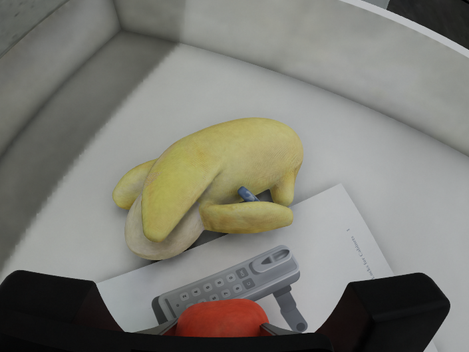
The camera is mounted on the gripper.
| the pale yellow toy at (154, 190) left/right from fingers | Left 2.8 cm. |
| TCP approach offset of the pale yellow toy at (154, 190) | 2.5 cm. |
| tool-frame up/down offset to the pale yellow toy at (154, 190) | Up 6.9 cm. |
